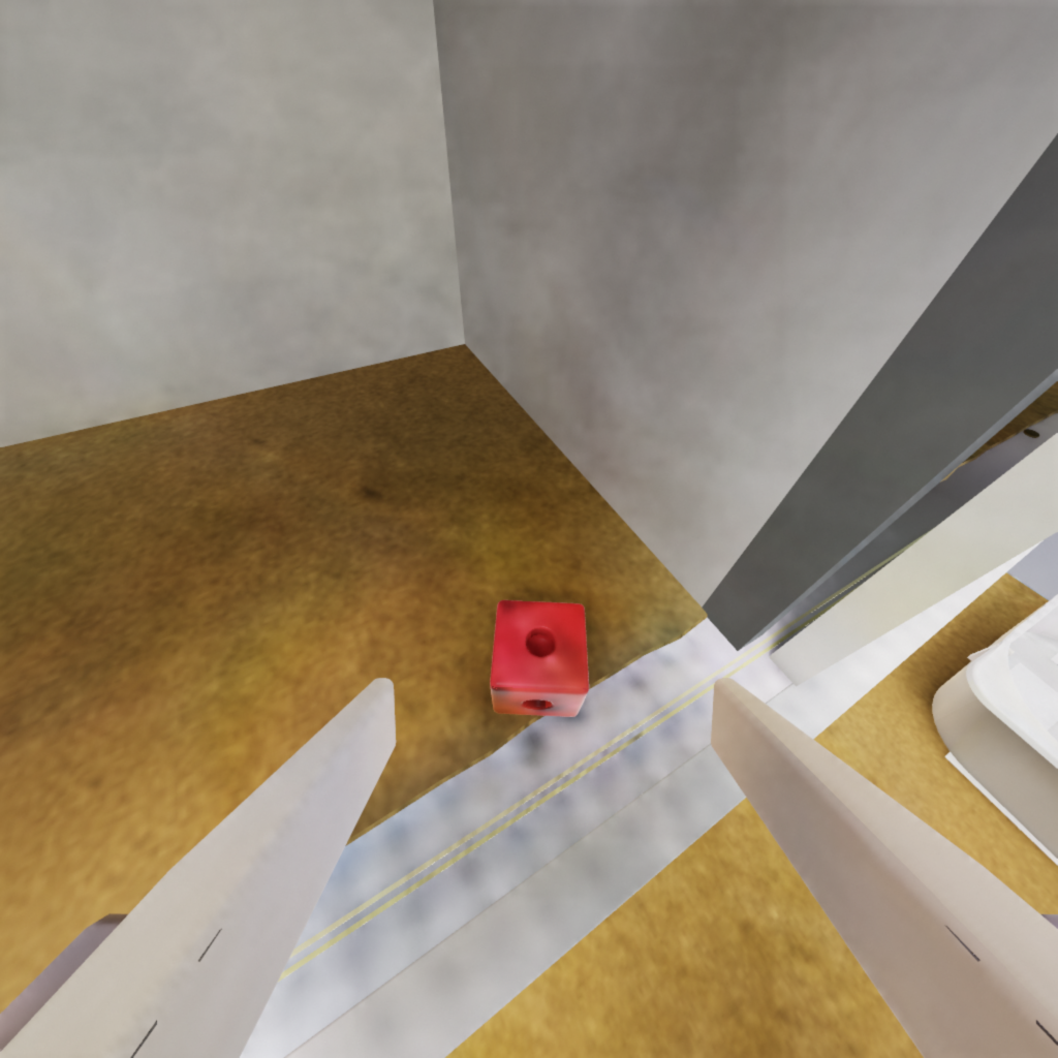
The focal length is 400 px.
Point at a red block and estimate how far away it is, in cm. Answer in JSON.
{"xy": [549, 668], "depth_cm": 13.9}
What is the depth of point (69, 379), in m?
0.24
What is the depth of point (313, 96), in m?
0.21
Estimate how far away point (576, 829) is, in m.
0.14
